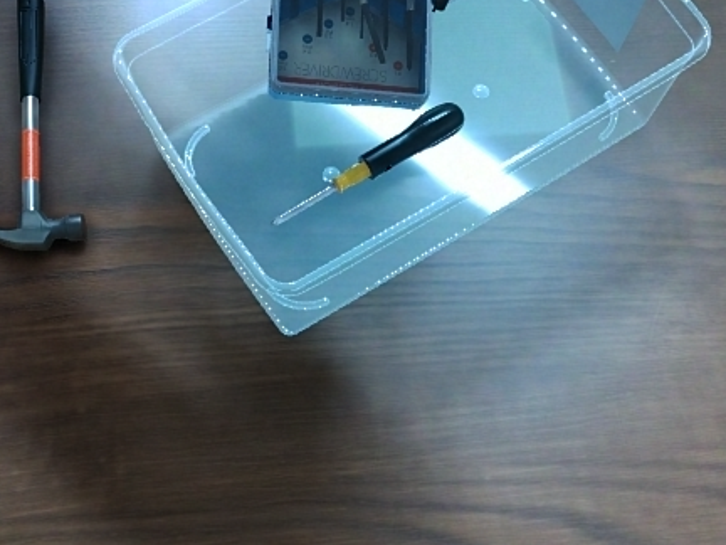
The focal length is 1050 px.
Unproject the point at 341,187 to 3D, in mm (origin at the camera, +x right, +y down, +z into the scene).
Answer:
(-13, -53, 660)

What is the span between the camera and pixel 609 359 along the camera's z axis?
63.9cm

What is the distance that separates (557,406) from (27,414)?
1.009 ft

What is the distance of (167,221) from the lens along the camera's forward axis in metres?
0.66

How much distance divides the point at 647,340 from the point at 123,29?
1.316 ft

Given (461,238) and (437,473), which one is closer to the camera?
(437,473)

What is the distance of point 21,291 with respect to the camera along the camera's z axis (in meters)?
0.64

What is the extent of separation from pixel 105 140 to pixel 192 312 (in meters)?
0.13

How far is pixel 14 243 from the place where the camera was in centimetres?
63.7

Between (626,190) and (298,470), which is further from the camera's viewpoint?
(626,190)

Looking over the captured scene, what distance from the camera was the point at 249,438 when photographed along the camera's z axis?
23.99 inches

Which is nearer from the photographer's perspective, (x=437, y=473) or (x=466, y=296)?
(x=437, y=473)

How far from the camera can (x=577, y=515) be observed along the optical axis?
1.970ft

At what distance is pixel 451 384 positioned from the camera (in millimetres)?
628

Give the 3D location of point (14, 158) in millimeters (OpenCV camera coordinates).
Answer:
(-219, -71, 673)

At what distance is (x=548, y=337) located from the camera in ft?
2.11

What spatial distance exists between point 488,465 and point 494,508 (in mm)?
25
